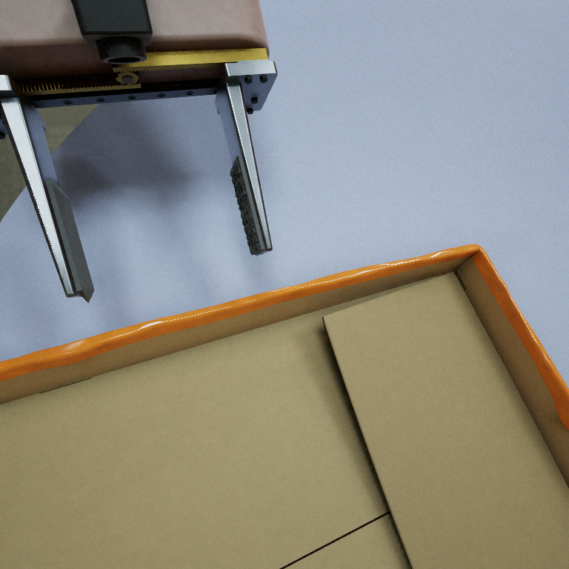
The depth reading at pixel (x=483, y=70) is 15 inches.
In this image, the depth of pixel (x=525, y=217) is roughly 12 inches.
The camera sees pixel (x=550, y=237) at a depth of 12 inches.
